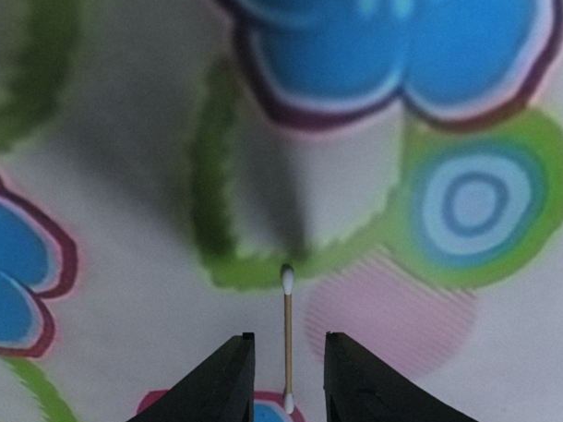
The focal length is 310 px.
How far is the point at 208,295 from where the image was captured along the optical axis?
0.095 meters

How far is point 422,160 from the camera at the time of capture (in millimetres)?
77

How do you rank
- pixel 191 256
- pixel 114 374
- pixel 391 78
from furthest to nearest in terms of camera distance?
pixel 114 374 > pixel 191 256 > pixel 391 78

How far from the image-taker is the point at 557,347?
0.103 meters

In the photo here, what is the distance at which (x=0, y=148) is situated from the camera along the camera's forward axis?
3.04 inches

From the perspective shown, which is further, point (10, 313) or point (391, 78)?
point (10, 313)

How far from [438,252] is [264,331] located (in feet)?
0.197

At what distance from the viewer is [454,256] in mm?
88

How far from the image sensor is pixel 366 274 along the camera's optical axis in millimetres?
91

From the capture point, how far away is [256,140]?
7.5 cm

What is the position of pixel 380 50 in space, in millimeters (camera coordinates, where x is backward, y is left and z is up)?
(-67, -22, 35)

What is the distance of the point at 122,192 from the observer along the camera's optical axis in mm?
82

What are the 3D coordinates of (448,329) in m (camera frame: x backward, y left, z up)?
(-0.100, -0.055, -0.039)

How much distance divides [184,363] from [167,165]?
0.236 feet

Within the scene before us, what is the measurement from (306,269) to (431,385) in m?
0.070

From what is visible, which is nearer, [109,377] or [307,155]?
[307,155]

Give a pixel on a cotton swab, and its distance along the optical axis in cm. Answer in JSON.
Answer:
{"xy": [290, 402], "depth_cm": 11.2}

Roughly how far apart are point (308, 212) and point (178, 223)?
0.118ft
